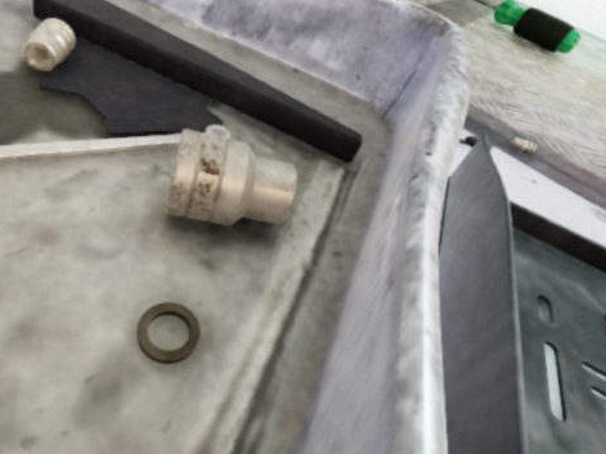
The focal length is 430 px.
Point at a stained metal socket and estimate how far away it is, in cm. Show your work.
Pixel: (206, 181)
Endpoints: (173, 170), (294, 195)
Span in the image = √((294 - 173)² + (195 - 170)²) = 124 px
Actual span ≈ 4.2 cm
Distance = focal length · actual span / span in the image = 430 · 4.2 / 124 = 14.6 cm
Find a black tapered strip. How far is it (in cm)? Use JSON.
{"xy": [156, 57], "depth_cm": 22.2}
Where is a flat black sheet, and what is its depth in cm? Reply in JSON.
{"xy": [121, 102], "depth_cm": 19.8}
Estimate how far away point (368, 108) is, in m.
0.268
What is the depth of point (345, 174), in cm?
20.8
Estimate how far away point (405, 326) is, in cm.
6.9
